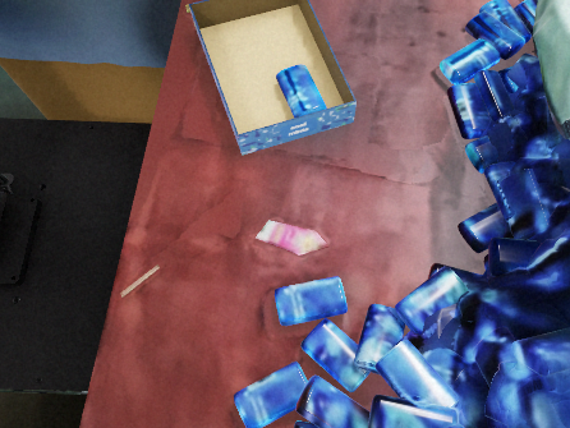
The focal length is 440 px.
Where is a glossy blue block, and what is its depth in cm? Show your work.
Position in the image: (284, 397)
Edge pixels: (263, 378), (283, 416)
Span in the image = √((283 − 263)² + (416 − 378)²) = 43 px
Real span ≈ 3.6 cm
Depth = focal length × real span / span in the image = 440 × 3.6 / 43 = 36.8 cm
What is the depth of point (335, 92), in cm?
49.2
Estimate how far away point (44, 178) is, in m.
0.837
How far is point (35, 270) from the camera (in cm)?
78.2
